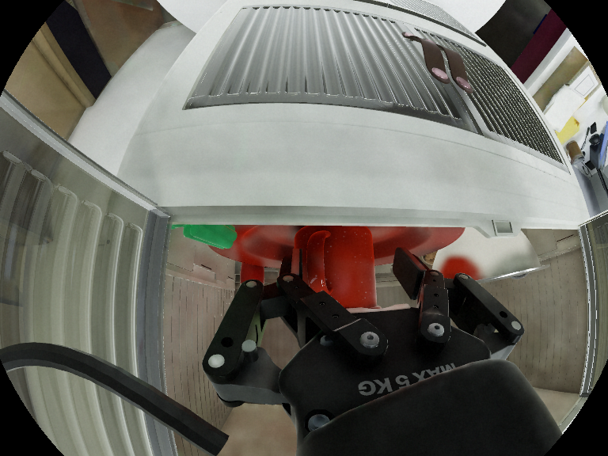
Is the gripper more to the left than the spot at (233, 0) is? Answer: no
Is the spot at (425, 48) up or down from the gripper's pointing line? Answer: up
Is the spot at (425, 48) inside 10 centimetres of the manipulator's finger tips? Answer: no
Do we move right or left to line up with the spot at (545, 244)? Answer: right
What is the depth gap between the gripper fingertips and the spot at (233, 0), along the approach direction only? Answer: about 4.9 inches
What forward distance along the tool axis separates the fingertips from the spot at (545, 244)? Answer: about 0.5 inches
